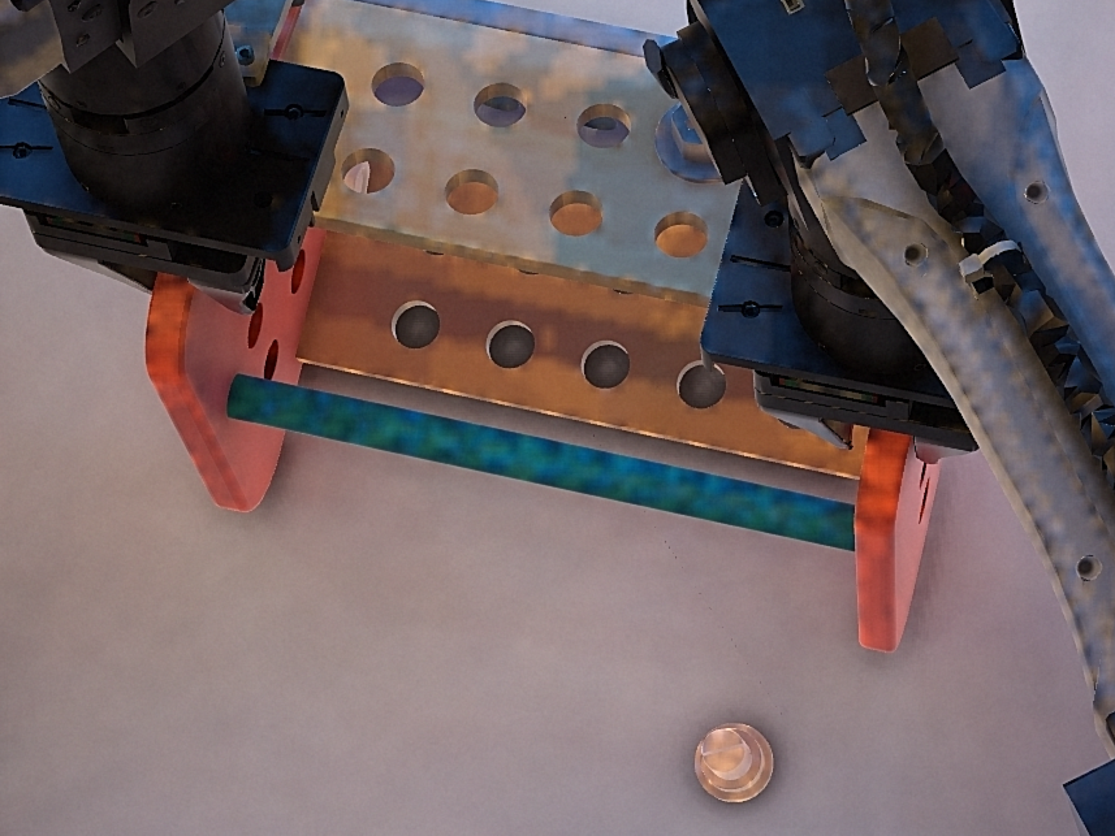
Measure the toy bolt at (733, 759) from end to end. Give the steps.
Actual size ≈ 2.7 cm
Endpoints: (733, 723), (733, 801)
Size in pixels = 801 - 723 = 78 px
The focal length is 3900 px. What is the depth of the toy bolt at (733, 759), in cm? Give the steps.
Depth = focal length · actual size / size in pixels = 3900 · 2.7 / 78 = 135.0 cm
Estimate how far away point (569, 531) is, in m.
1.38
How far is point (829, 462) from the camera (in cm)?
135.8
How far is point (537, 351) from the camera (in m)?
1.38
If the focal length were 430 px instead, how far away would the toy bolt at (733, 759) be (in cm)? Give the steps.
Depth = focal length · actual size / size in pixels = 430 · 2.7 / 78 = 14.9 cm
